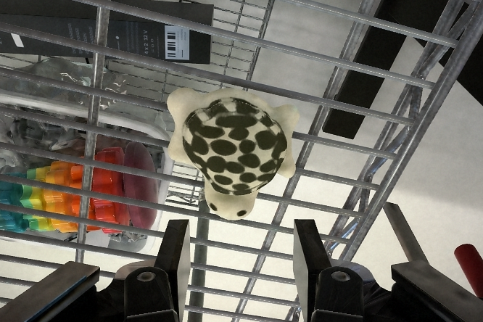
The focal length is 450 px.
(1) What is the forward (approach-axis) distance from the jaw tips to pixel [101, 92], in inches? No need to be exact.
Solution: Roughly 2 in
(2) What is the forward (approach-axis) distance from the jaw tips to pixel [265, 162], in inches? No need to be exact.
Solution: Roughly 1 in
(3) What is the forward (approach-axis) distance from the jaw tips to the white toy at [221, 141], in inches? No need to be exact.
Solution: Roughly 1 in
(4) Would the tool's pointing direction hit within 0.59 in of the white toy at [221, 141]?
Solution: No
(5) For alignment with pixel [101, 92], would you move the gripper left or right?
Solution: Left
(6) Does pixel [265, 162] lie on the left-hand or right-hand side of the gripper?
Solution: Right
